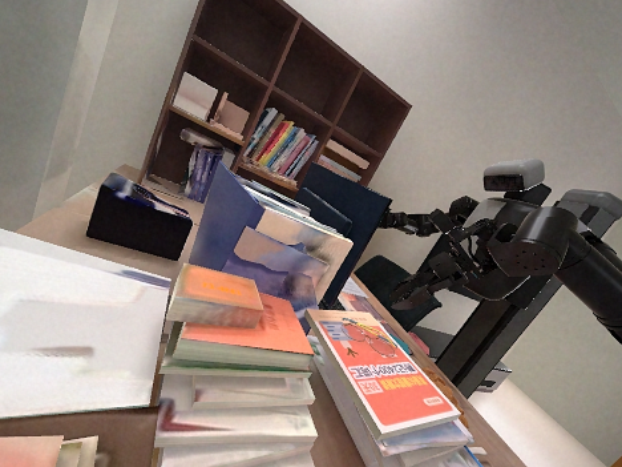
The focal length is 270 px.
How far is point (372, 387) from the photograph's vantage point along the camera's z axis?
42.9cm

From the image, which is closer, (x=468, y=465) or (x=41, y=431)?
(x=41, y=431)

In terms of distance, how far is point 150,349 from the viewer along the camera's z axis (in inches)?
12.86

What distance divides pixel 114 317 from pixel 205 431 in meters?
0.18

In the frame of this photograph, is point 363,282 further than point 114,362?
Yes

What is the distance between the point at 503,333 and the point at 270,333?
1.01 m

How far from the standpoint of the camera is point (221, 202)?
1.915 ft

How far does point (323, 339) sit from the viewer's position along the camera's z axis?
50.0cm

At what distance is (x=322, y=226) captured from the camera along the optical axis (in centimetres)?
54.3

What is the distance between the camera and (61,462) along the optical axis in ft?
0.61

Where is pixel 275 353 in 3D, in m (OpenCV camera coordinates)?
(-0.051, 0.169, 0.377)

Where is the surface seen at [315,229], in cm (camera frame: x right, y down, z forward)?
(0.7, -0.7, 50.1)

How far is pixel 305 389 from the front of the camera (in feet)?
1.39

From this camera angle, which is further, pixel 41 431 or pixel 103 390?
pixel 103 390

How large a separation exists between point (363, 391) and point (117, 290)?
394 mm

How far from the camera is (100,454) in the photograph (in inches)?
8.65

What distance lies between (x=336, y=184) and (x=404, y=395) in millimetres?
690

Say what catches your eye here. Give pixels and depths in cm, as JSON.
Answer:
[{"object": "small orange box", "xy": [209, 294], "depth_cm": 34.5}, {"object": "coral vocabulary book", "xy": [396, 395], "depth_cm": 43.2}]
